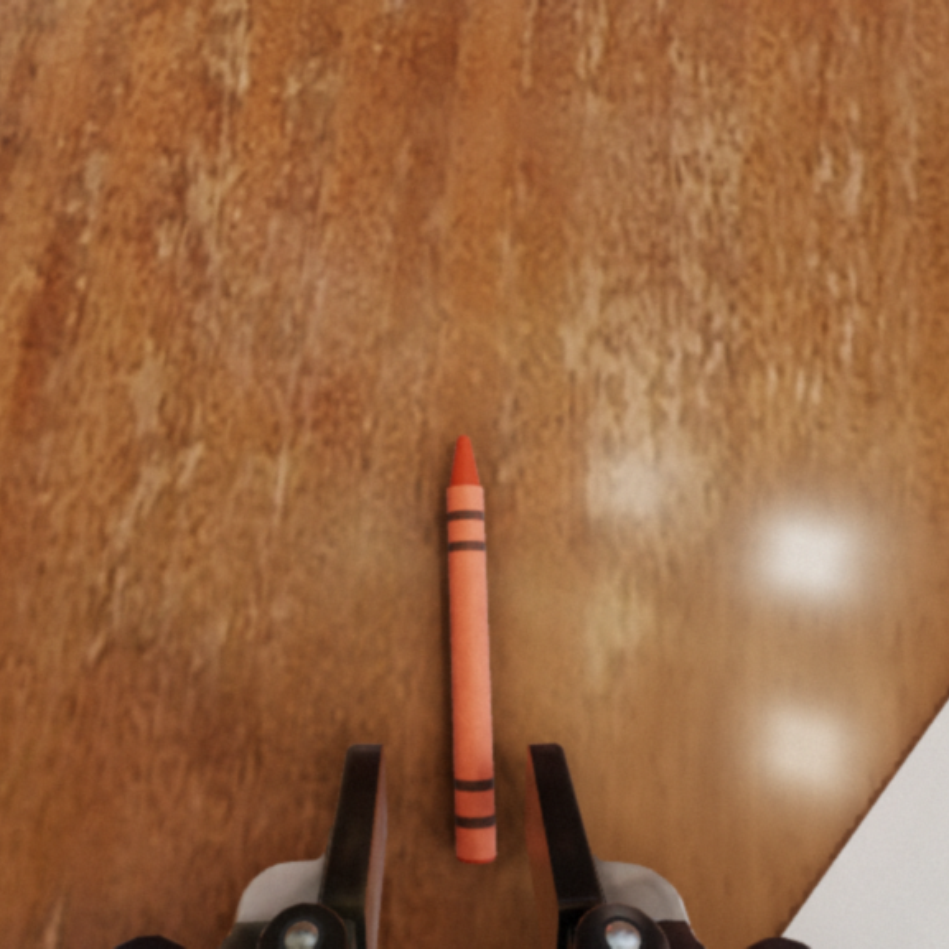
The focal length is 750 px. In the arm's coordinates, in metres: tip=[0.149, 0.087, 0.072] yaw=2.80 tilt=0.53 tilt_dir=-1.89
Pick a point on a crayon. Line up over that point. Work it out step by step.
Crayon: pixel (462, 549)
Going straight down, the gripper lands at: (453, 772)
Error right in the picture ≈ 0.003 m
Error up in the picture ≈ 0.046 m
Picture right, in the arm's axes = (cos(yaw), sin(yaw)) = (cos(2.80), sin(2.80)) = (-0.942, 0.335)
Picture up, in the arm's axes = (-sin(yaw), cos(yaw)) = (-0.335, -0.942)
Move = error right · picture right + error up · picture up = 0.003 · (-0.942, 0.335) + 0.046 · (-0.335, -0.942) = (-0.018, -0.042) m
New position = tip + move = (0.149, 0.087) + (-0.018, -0.042) = (0.131, 0.045) m
Distance to move = √((-0.018)² + (-0.042)²) = 0.046 m
Already lined up (within 0.02 m)? 0.046 ≥ 0.02, so no
